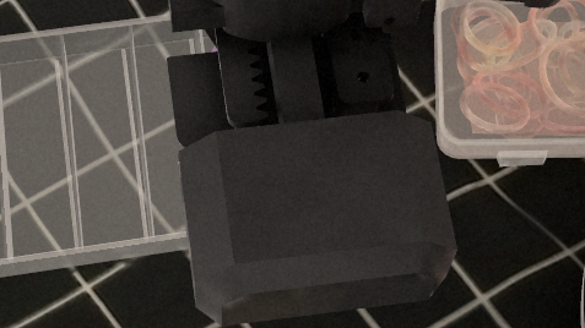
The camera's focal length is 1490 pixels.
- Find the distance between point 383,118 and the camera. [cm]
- 35.1 centimetres
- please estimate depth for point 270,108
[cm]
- 37.1 centimetres
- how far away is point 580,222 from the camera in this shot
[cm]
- 49.9 centimetres
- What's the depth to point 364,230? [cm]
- 33.9 centimetres
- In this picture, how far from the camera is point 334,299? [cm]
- 35.0 centimetres
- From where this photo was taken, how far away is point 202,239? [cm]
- 34.3 centimetres
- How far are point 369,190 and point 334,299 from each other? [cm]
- 2.8 centimetres
